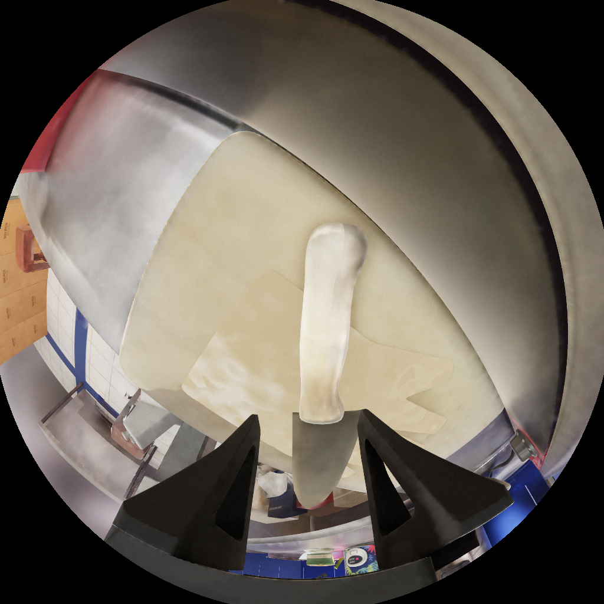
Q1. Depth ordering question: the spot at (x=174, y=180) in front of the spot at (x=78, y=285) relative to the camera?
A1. yes

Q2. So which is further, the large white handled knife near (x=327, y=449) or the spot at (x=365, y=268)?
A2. large white handled knife near (x=327, y=449)

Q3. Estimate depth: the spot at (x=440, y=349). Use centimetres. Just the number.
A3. 13.2

